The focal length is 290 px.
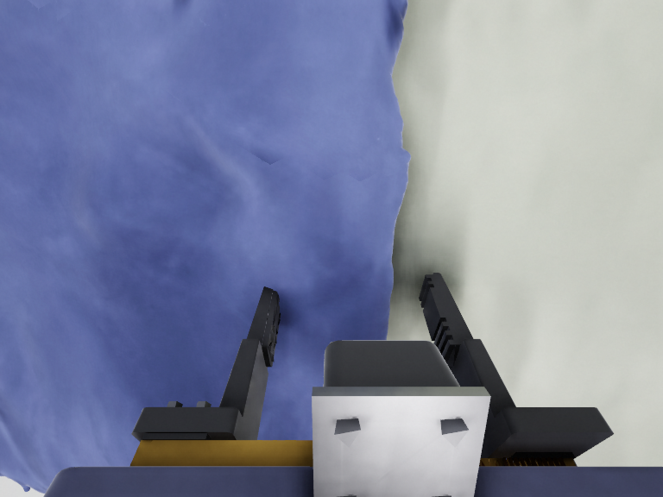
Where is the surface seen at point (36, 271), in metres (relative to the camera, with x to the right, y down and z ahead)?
(-0.165, 0.013, 0.165)

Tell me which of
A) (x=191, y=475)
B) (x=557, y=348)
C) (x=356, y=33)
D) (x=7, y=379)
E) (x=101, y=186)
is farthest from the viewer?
(x=7, y=379)

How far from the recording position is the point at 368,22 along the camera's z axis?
0.096 m

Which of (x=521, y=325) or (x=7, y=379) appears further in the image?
(x=7, y=379)

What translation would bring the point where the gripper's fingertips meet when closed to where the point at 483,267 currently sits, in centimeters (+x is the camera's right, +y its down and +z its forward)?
(6.3, -0.8, 0.2)

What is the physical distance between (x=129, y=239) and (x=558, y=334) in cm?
20.7

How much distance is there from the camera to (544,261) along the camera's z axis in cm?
13.7

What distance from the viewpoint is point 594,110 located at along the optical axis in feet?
0.396

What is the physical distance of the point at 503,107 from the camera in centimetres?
12.5

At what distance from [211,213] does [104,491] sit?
100mm

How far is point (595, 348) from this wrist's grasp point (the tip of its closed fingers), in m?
0.121

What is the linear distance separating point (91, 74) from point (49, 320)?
0.470 feet

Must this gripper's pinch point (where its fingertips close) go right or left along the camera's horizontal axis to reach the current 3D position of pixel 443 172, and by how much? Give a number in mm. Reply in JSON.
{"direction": "right", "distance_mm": 40}

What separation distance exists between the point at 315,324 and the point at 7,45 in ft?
0.532

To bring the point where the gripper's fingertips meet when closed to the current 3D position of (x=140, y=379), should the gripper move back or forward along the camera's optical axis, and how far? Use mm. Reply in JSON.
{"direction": "forward", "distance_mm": 25}

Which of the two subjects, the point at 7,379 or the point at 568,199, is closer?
the point at 568,199

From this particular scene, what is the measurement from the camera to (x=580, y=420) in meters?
0.077

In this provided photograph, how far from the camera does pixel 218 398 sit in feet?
0.509

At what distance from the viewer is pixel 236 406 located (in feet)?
0.280

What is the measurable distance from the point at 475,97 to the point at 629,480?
130 mm

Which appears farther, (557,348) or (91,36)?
(557,348)

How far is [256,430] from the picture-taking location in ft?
0.327

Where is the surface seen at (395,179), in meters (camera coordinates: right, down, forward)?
(0.026, -0.028, 0.118)

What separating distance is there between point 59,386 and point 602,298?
30.2cm

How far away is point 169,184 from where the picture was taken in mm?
128

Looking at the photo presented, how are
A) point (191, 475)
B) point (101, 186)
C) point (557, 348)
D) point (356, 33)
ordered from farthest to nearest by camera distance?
1. point (557, 348)
2. point (101, 186)
3. point (356, 33)
4. point (191, 475)

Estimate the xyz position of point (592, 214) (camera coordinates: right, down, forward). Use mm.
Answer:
(115, -15, 129)
